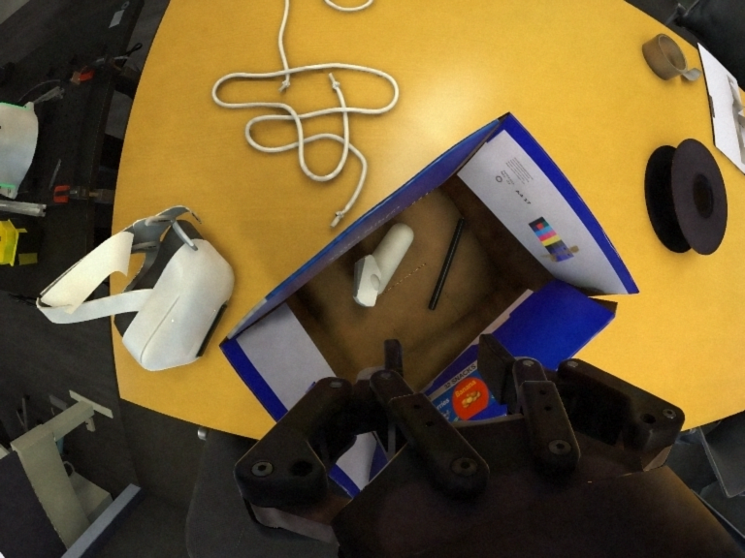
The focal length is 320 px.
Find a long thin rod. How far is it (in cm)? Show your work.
Location: (447, 265)
Opposite edges: (431, 309), (462, 219)
Size in the image = sqrt((462 - 431)^2 + (309 - 219)^2) = 95 px
Physical size: about 12.2 cm
Distance from the camera = focal length * physical size / size in the image = 320 * 12.2 / 95 = 41.1 cm
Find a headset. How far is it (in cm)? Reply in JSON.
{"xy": [166, 295], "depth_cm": 31.5}
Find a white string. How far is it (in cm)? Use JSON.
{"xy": [247, 136], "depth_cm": 37.9}
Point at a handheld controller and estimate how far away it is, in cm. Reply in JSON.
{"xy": [395, 243], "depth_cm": 37.5}
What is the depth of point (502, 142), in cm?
18.7
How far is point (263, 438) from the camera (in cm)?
8.1
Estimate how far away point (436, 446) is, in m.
0.071
